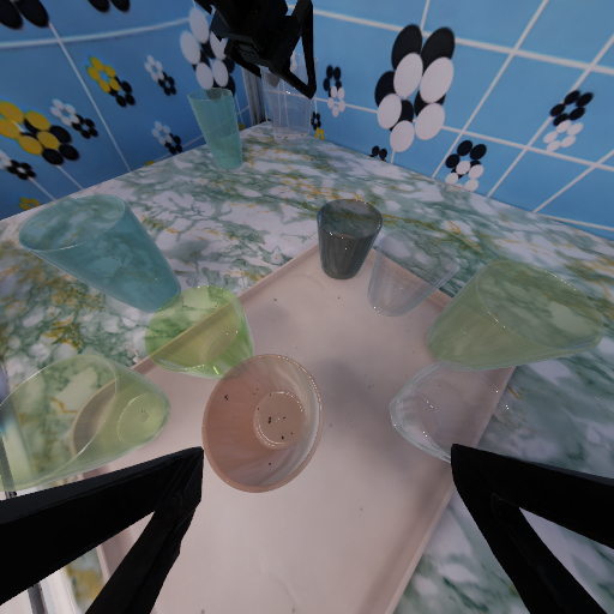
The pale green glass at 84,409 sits 164 mm from the camera.
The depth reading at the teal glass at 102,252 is 166 mm.
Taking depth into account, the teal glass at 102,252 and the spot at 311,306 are 203 mm apart.
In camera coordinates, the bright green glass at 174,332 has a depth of 177 mm.
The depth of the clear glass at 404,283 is 179 mm.
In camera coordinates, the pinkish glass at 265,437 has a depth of 177 mm.
